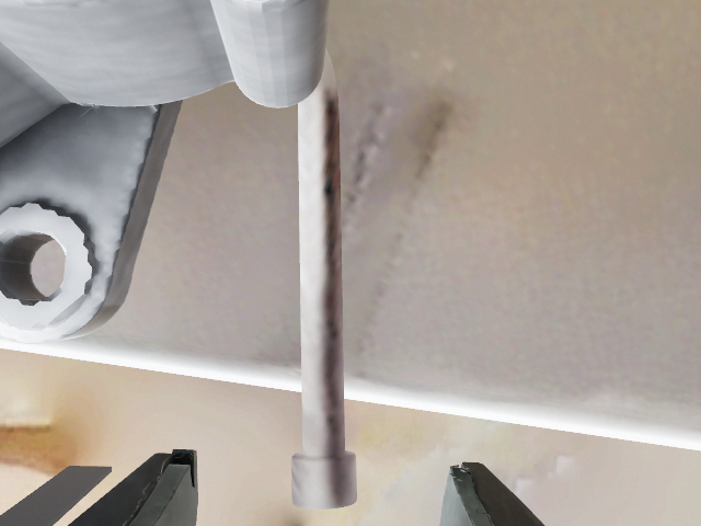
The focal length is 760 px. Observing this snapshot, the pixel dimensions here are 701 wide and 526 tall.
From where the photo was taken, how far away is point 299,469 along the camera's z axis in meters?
0.17

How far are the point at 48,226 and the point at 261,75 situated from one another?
0.169 feet

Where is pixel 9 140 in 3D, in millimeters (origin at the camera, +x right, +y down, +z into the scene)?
(-62, -22, 137)

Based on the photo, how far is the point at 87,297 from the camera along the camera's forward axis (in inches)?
5.51

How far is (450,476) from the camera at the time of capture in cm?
9.0

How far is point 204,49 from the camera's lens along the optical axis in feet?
0.39

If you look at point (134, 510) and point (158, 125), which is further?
point (158, 125)

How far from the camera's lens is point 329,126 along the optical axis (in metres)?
0.18

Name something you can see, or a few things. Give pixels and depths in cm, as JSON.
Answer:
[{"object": "long bolt", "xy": [320, 467], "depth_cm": 17.2}]

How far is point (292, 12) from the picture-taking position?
0.309 ft

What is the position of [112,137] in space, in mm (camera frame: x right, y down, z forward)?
(-45, -24, 142)

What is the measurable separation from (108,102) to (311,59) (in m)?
0.04

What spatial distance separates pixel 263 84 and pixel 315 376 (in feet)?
0.25

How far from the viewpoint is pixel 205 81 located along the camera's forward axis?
13.2cm

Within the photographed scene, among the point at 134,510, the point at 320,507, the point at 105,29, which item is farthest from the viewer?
the point at 320,507

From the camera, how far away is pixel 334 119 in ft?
0.60

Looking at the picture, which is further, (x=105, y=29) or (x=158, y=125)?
(x=158, y=125)
